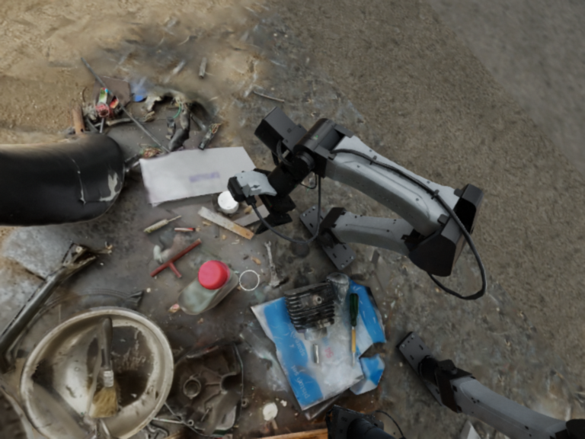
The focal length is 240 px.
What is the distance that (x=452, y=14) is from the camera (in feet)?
3.556

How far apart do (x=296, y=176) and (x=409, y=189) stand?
0.202 meters

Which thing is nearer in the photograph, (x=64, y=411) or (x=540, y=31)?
(x=64, y=411)

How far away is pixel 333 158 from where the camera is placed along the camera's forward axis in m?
0.357

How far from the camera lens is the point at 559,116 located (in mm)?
1047

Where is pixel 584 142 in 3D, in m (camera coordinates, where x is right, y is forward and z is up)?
(1.239, 1.036, 0.325)

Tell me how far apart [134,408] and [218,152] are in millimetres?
679

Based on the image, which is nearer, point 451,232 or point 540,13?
point 451,232

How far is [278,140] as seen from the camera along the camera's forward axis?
0.435m

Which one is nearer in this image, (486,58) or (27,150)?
(27,150)

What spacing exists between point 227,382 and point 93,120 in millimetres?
801

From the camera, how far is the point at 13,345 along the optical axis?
55.8 cm

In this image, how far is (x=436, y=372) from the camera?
58.7 cm

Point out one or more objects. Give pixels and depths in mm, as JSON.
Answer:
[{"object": "brush", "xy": [102, 402], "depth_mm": 535}, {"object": "white paper sheet", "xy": [168, 180], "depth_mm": 704}, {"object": "black motorcycle seat", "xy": [87, 177], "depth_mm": 531}, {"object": "dark engine cover", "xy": [205, 408], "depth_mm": 563}, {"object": "yellow green screwdriver", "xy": [355, 309], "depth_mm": 678}]

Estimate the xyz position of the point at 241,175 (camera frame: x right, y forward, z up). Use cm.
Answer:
(-9.4, 44.6, 8.0)

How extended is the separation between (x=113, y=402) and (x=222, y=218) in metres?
0.480

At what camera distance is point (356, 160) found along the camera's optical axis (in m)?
0.355

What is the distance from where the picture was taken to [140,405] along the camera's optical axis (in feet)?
1.833
